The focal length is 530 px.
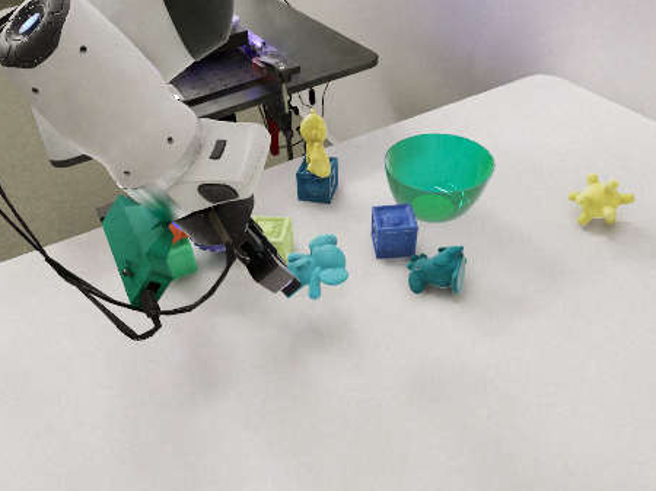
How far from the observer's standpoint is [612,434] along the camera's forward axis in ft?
1.841

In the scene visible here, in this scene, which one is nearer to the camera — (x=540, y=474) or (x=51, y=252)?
(x=540, y=474)

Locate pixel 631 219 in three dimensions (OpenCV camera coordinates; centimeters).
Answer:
(42.1, -3.3, 80.8)

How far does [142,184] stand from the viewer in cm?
41.2

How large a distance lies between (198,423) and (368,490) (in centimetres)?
19.4

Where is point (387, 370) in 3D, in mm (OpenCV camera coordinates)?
(62, 147, 620)

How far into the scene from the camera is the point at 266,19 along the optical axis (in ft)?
3.876

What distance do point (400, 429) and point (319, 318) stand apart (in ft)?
0.575

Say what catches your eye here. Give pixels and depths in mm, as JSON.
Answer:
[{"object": "blue toy elephant", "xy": [321, 258], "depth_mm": 603}, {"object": "teal toy", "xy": [451, 262], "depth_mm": 684}, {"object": "yellow knobby toy", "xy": [594, 195], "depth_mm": 772}, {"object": "blue cube", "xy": [400, 225], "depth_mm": 733}, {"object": "green bowl", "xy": [413, 172], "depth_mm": 860}]

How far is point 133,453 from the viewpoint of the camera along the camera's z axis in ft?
1.779

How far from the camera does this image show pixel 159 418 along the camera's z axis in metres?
0.573

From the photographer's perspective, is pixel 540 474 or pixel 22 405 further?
pixel 22 405

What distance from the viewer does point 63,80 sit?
13.39 inches

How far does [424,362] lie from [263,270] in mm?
247

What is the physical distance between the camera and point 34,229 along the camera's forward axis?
71.89 inches

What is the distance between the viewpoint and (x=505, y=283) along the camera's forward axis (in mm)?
719

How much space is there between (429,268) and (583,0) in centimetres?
67.3
